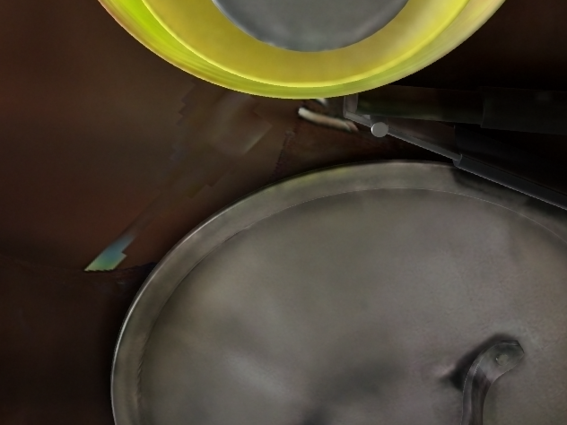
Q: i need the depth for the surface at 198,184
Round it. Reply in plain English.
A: In camera coordinates, the surface at 198,184 has a depth of 0.34m.
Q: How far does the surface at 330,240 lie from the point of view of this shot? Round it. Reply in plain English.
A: In this image, the depth of the surface at 330,240 is roughly 0.35m.
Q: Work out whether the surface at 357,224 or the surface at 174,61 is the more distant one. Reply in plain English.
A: In terms of distance to the camera, between the surface at 357,224 and the surface at 174,61 the larger belongs to the surface at 357,224.
